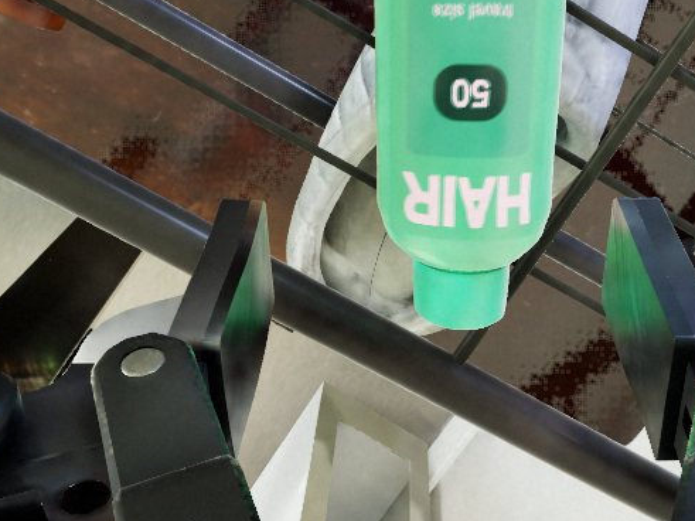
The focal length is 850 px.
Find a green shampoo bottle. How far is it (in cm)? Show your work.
Pixel: (447, 94)
Edge pixels: (375, 63), (560, 74)
Apparent size = √((560 - 375)² + (74 - 63)²) = 185 px
True size ≈ 3.9 cm
Depth = focal length × true size / apparent size = 850 × 3.9 / 185 = 17.9 cm
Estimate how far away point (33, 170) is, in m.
0.200
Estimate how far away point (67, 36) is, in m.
0.510
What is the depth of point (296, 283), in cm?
21.1
